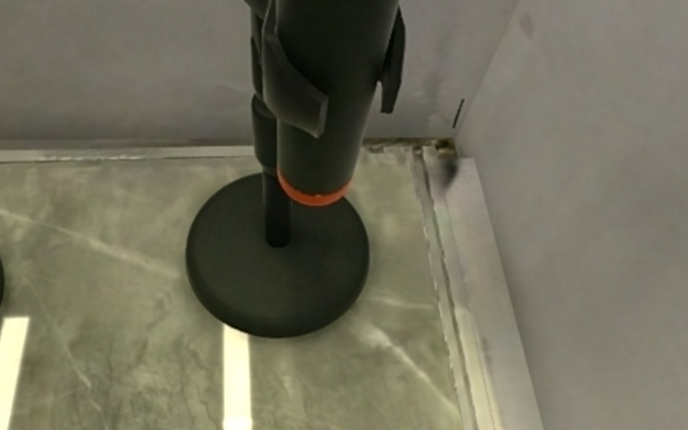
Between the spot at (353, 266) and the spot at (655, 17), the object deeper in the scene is the spot at (353, 266).
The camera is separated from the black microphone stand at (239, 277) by 369 millimeters.
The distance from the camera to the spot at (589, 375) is 320 millimeters.
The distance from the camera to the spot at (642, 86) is 278 millimeters.
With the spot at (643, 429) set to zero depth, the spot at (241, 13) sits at 112 millimeters.
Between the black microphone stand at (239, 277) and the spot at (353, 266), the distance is 70 millimeters.
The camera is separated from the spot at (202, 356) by 360 millimeters.
